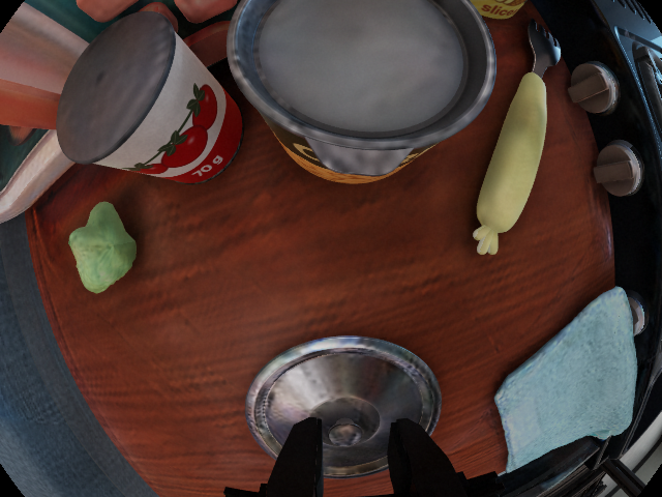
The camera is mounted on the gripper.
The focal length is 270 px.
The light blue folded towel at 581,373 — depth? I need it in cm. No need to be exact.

~10 centimetres

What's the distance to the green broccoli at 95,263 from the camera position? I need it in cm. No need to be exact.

~8 centimetres

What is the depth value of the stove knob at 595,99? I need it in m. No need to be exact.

~0.08 metres

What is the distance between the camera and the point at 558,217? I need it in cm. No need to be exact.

~11 centimetres

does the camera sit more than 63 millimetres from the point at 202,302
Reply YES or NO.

YES

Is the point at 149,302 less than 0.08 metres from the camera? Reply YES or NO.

NO

